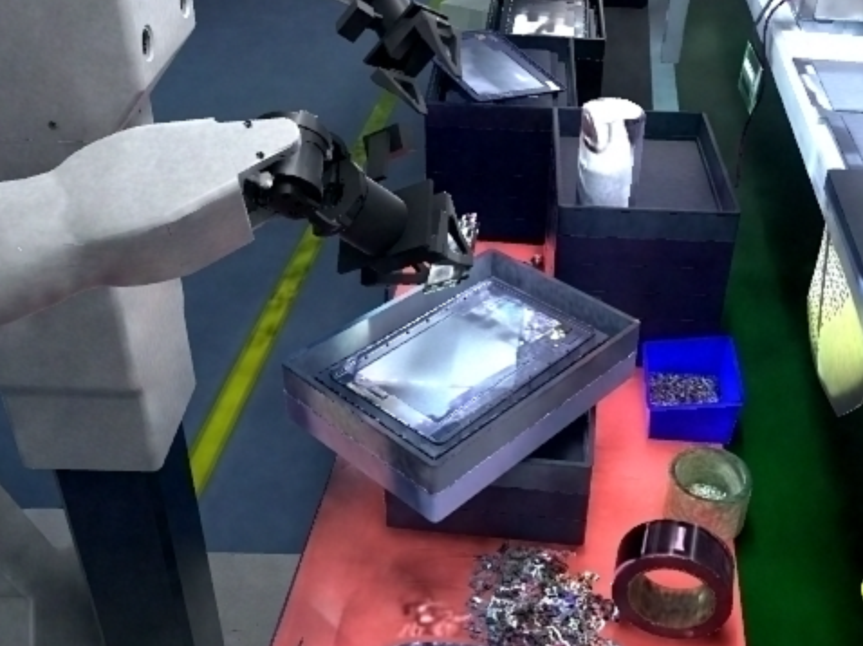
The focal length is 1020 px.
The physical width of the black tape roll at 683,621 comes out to 11.4 cm.
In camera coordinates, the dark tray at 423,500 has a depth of 92.7 cm.
